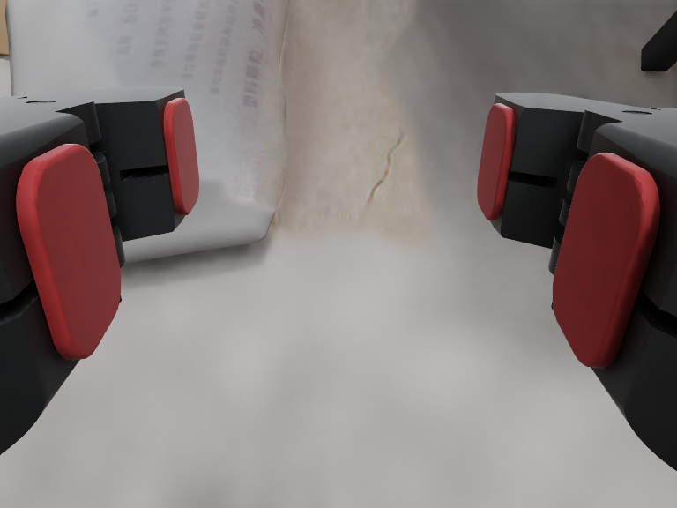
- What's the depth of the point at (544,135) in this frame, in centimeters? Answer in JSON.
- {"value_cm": 12.1}
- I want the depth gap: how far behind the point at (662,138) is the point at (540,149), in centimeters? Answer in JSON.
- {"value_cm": 5.1}
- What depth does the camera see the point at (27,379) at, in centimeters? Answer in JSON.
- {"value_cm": 6.5}
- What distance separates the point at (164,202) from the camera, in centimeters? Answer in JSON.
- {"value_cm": 13.2}
